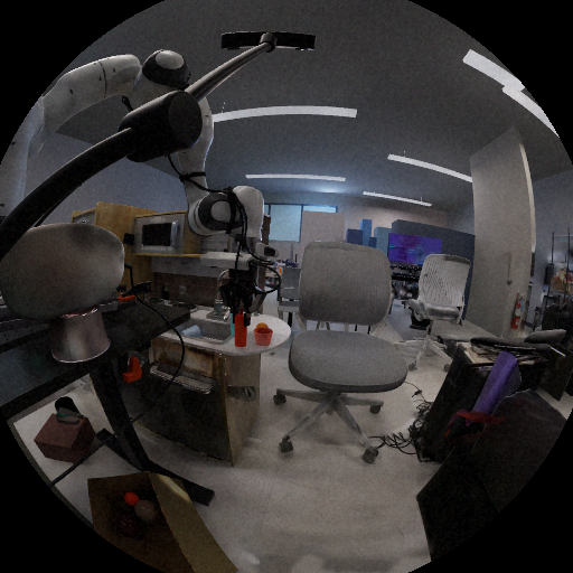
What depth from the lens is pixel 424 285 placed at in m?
1.507

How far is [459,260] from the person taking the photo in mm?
1288

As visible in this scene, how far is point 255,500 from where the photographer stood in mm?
480

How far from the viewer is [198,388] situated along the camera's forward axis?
0.546 m

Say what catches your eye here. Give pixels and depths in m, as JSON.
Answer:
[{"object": "microwave door", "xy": [169, 228], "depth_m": 0.777}, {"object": "grey chair", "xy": [327, 294], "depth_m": 1.013}, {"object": "red ketchup bottle", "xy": [240, 320], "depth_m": 0.541}]

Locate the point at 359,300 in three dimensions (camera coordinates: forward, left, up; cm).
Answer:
(100.6, -35.9, -6.8)

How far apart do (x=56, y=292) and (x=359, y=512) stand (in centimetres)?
97.7

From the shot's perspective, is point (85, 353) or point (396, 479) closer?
point (85, 353)

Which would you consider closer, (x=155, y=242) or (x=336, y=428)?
(x=155, y=242)

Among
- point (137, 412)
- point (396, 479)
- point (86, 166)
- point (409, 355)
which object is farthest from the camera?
point (409, 355)

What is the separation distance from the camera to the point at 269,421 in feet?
3.087

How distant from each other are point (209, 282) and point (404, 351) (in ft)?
6.119

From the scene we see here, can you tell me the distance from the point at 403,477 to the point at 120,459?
1.174m

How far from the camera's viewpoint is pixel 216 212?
42.1cm

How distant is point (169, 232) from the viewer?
2.554 ft

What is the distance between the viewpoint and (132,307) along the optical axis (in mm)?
385

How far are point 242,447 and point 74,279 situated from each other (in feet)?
2.985

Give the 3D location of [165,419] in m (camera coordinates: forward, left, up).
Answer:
(0.656, 0.492, -0.538)
